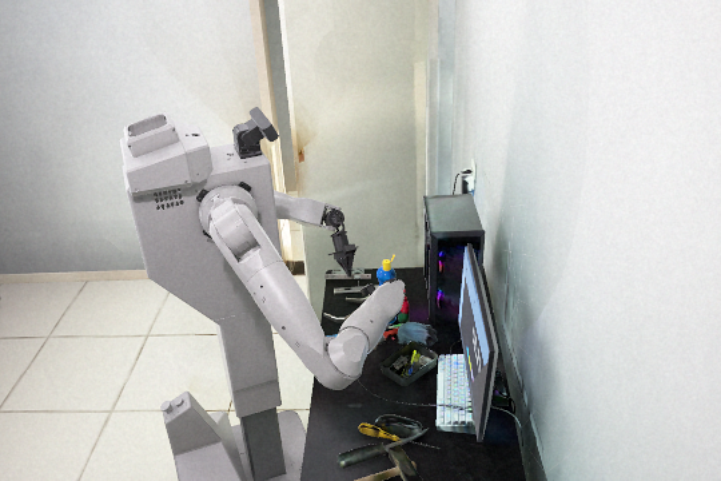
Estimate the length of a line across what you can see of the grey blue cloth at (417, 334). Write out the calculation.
True size ≈ 13.1 cm
Opposite edges: (397, 332), (436, 336)
Size in pixels = sqrt((436 - 397)^2 + (336 - 332)^2) = 39 px
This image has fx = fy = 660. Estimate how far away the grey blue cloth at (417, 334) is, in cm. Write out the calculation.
Depth = focal length * true size / size in pixels = 660 * 13.1 / 39 = 221.7 cm
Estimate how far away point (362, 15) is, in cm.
294.3
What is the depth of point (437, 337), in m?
2.210
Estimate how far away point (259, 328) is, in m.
2.024
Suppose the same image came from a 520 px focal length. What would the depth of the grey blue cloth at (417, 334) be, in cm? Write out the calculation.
Depth = focal length * true size / size in pixels = 520 * 13.1 / 39 = 174.7 cm
